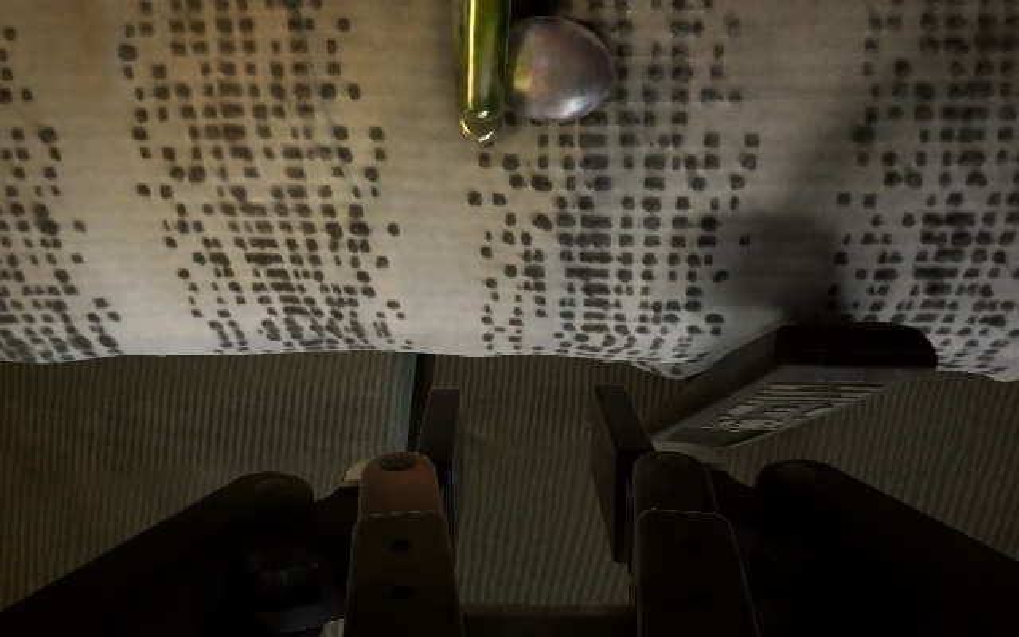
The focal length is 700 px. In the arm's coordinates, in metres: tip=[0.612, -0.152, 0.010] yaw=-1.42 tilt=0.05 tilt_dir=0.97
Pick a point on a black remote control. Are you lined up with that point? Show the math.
Black remote control: at (870, 359)
Spot straight below the gripper: (530, 323)
Gap right in the picture ≈ 0.101 m
Gap up in the picture ≈ 0.003 m
Picture right, in the arm's axes = (cos(yaw), sin(yaw)) = (cos(-1.42), sin(-1.42)) = (0.150, -0.989)
Picture up, in the arm's axes = (-sin(yaw), cos(yaw)) = (0.989, 0.150)
Move = gap right × picture right + gap up × picture up = 0.101 × (0.150, -0.989) + 0.003 × (0.989, 0.150) = (0.018, -0.099) m
Goal = tip + move = (0.612, -0.152) + (0.018, -0.099) = (0.630, -0.251) m
Distance to move = √(0.018² + (-0.099)²) = 0.101 m
Lined up (within 0.02 m)? 0.101 ≥ 0.02, so no
